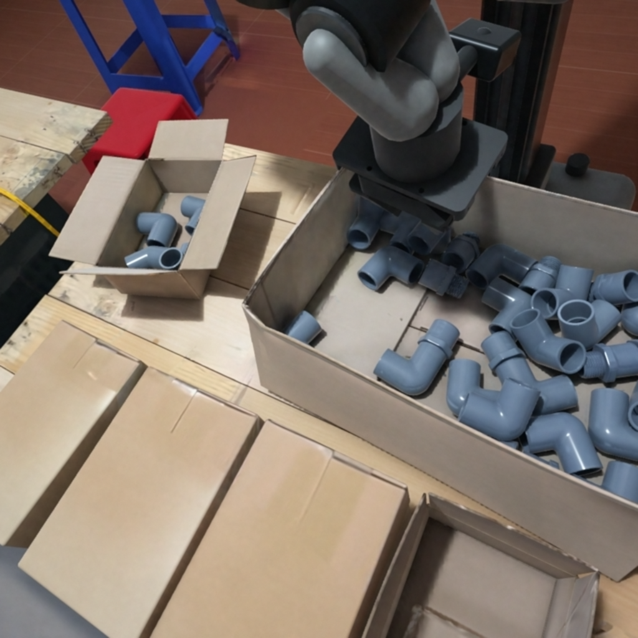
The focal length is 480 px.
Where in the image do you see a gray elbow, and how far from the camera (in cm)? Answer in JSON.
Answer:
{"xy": [504, 410], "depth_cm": 35.2}

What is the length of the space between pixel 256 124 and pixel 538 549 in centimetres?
153.7

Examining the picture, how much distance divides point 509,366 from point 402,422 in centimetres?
10.9

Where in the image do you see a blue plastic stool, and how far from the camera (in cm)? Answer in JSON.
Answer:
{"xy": [169, 56], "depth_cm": 148.5}

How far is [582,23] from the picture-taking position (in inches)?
58.32

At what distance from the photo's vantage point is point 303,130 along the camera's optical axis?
150.9 centimetres

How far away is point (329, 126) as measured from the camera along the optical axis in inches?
58.75

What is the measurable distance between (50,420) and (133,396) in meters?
0.07

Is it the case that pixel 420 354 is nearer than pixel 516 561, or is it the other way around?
pixel 516 561

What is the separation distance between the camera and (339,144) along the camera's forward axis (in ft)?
1.12

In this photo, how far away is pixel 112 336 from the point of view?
532mm

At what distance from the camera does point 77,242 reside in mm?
526

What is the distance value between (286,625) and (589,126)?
1.42 metres

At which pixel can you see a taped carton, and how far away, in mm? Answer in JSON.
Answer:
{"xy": [278, 579], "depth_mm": 281}

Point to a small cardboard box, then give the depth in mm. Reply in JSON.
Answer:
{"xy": [187, 167], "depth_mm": 572}

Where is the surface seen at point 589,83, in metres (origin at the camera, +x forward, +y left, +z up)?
(1.354, -0.761, 0.663)

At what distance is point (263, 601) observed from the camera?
27.7 centimetres

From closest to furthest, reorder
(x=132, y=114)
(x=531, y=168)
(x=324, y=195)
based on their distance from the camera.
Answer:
(x=324, y=195), (x=531, y=168), (x=132, y=114)

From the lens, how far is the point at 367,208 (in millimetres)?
482

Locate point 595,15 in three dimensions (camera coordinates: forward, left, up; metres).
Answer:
(1.487, -0.853, 0.936)

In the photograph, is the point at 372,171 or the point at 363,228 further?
the point at 363,228
